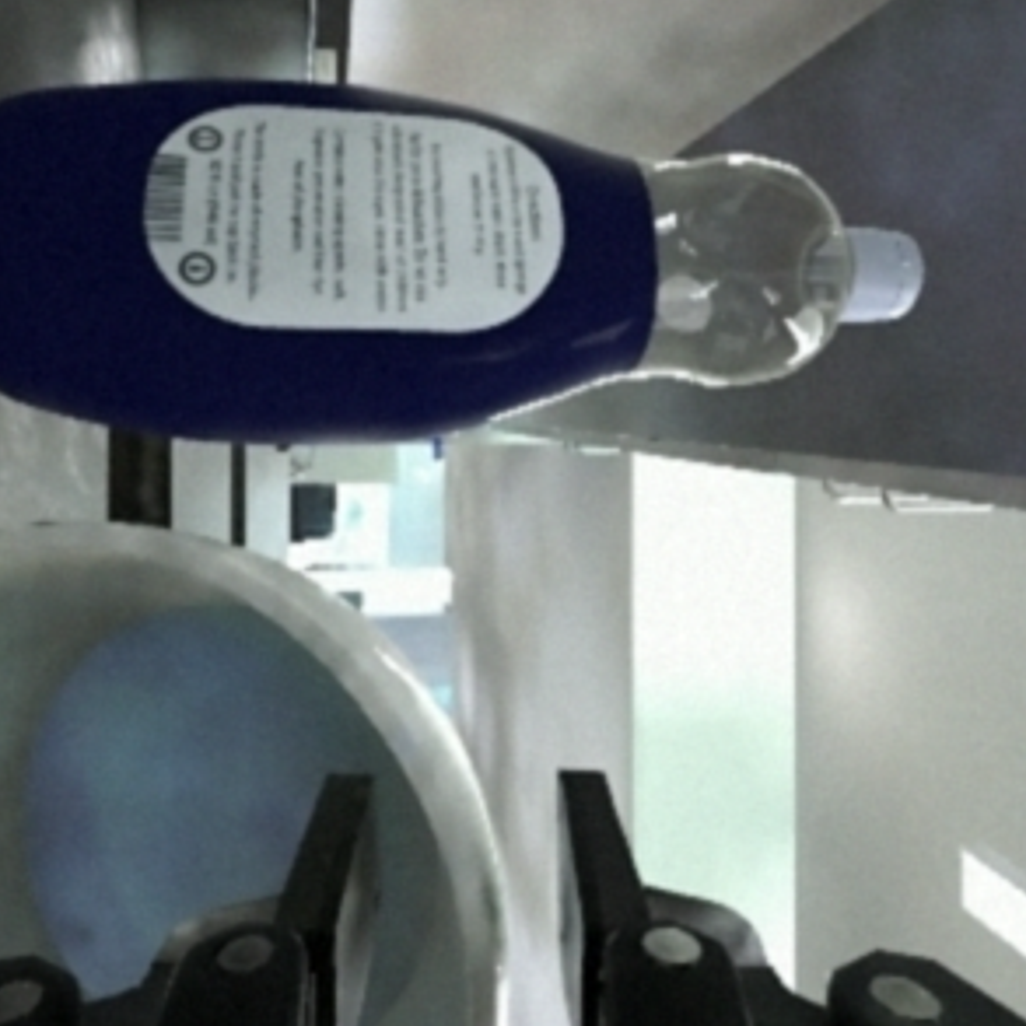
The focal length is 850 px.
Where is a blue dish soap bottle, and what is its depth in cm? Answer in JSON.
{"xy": [113, 313], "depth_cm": 20.2}
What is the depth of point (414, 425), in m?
0.224
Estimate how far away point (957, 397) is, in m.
0.511
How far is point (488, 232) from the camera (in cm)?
22.5
